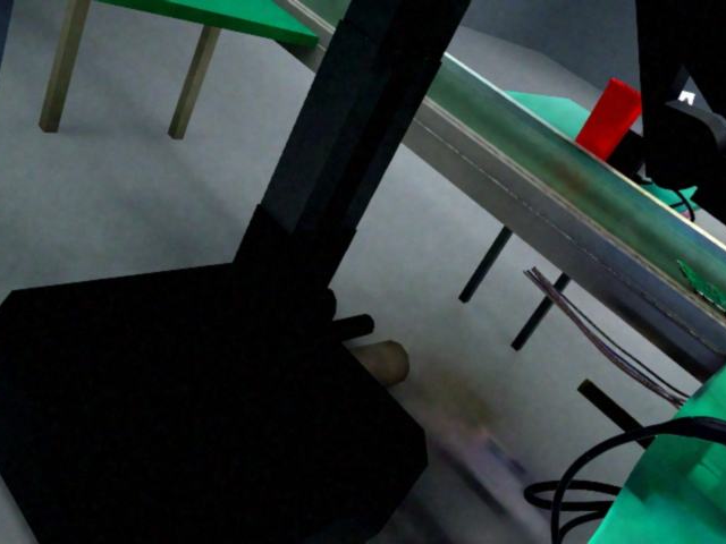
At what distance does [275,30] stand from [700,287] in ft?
2.80

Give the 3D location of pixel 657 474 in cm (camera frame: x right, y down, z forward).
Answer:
(25.4, 17.5, 57.8)

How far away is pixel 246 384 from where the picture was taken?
3.927 ft

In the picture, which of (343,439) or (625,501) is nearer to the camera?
(625,501)

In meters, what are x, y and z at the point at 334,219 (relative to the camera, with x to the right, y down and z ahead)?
(-0.043, -0.080, 1.026)

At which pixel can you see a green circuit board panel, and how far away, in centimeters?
(714,294), 103.0 centimeters

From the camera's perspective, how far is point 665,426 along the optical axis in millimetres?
408

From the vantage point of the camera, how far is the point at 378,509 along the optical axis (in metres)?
1.19

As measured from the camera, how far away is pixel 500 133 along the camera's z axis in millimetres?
1388

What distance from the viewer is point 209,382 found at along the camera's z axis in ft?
3.64

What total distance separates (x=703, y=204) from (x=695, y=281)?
17.7cm

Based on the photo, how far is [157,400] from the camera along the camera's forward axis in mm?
1081

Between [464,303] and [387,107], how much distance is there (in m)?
1.53

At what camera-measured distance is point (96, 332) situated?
114.4 centimetres

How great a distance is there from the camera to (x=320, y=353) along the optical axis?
53.70 inches

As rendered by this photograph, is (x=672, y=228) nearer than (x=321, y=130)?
No

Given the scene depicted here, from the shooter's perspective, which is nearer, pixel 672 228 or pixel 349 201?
pixel 349 201

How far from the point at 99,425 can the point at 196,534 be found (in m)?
0.22
